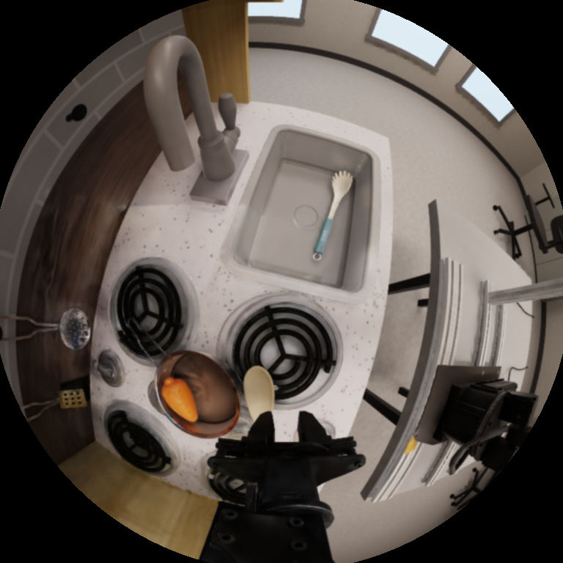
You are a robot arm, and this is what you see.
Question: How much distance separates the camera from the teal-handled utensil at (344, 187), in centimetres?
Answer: About 32.3 centimetres.

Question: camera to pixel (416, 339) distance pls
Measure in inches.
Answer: The depth is 33.0 inches.

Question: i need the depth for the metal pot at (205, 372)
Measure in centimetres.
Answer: It's about 19.0 centimetres away.

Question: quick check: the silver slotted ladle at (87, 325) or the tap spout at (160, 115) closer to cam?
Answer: Looks like the tap spout.

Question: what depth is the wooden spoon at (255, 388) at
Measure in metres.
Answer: I'd say 0.183 metres.

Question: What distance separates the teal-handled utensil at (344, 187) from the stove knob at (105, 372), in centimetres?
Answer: Best guess: 47.2 centimetres.

